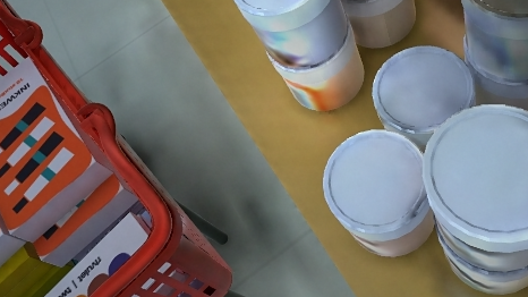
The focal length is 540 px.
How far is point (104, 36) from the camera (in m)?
1.630
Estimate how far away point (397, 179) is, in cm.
25.8
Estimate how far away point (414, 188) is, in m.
0.254
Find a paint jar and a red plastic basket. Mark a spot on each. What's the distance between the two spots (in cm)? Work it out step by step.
Paint jar: pixel (394, 204), depth: about 25.2 cm
Red plastic basket: pixel (168, 223), depth: about 40.2 cm
Gap in the image plane: about 15.5 cm
Depth gap = 40.2 - 25.2 = 15.0 cm
Total distance = sqrt(gap in the image plane^2 + depth gap^2) = sqrt(15.5^2 + 15.0^2) = 21.6 cm
